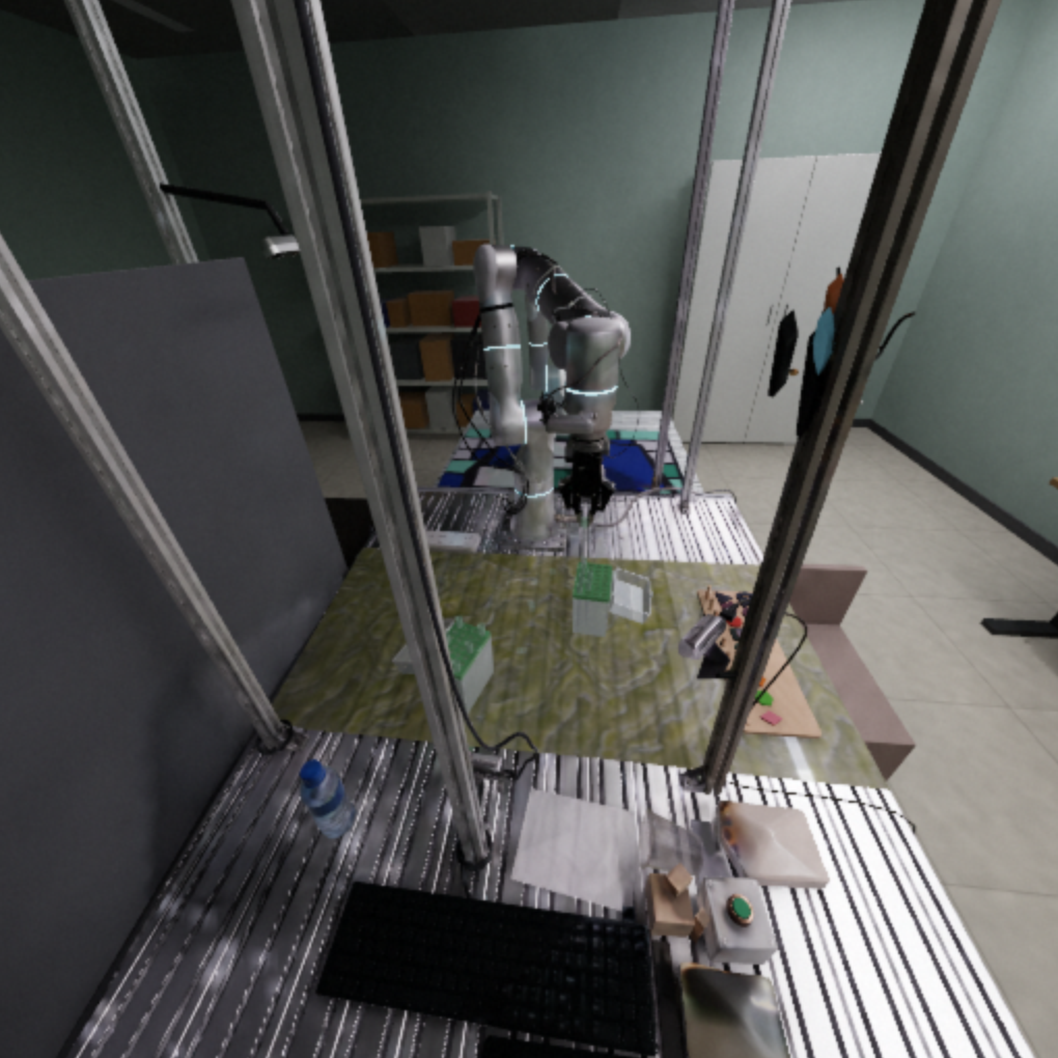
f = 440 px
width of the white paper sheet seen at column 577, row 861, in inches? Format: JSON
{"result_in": 7.3}
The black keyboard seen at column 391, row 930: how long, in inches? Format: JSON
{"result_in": 17.3}
